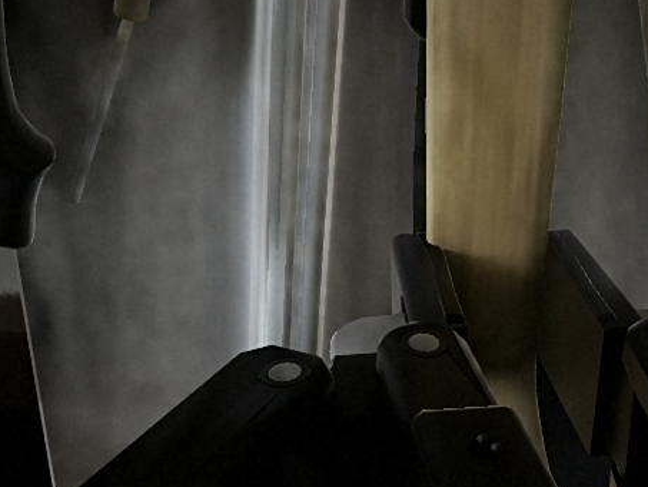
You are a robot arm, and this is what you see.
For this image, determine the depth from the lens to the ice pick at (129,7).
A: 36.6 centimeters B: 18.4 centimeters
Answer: B
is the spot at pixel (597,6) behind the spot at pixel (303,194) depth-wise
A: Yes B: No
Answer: A
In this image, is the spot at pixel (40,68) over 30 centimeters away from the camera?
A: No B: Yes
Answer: A
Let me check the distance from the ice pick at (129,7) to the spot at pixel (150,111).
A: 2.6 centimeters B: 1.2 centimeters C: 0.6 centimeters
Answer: A
